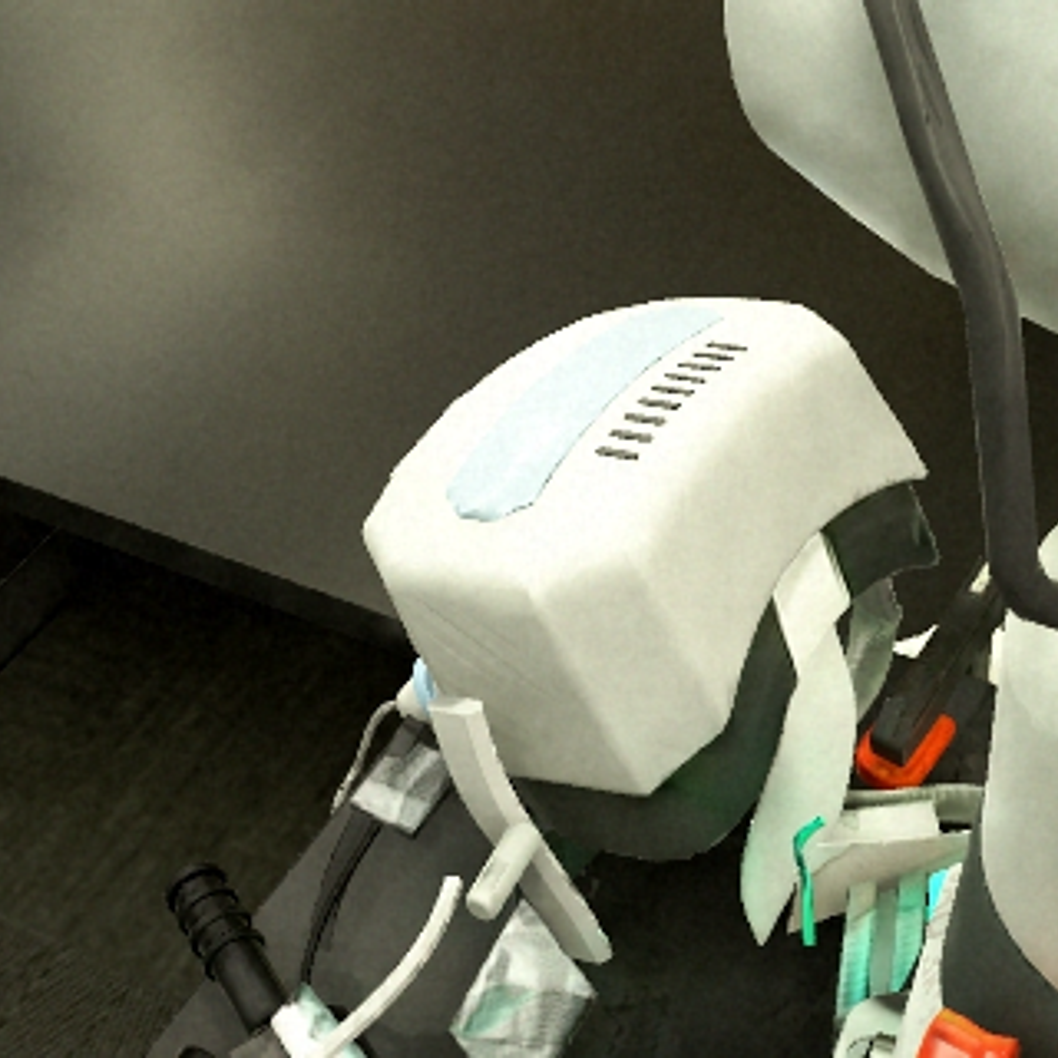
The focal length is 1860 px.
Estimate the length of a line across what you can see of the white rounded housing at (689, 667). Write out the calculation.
Actual size ≈ 20.8 cm
Edge pixels: (592, 317), (766, 941)
Size in pixels = √((766 − 592)² + (941 − 317)²) = 648 px
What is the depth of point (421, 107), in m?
1.375
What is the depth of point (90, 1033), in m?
1.643
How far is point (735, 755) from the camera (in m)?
0.517
